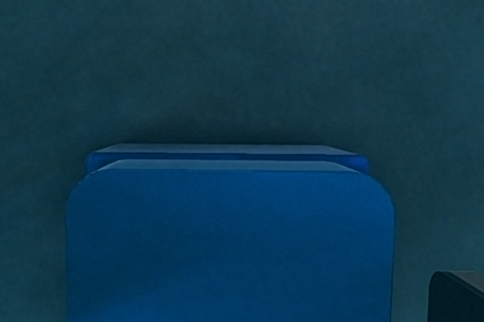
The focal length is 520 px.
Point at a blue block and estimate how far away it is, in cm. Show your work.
Location: (215, 305)
Edge pixels: (66, 306), (391, 306)
Size in the image = 391 - 66 = 325 px
Real size ≈ 6.0 cm
Distance from the camera = focal length · real size / size in the image = 520 · 6.0 / 325 = 9.6 cm
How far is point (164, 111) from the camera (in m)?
0.152
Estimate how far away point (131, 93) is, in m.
0.152
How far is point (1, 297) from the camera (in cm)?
15.9
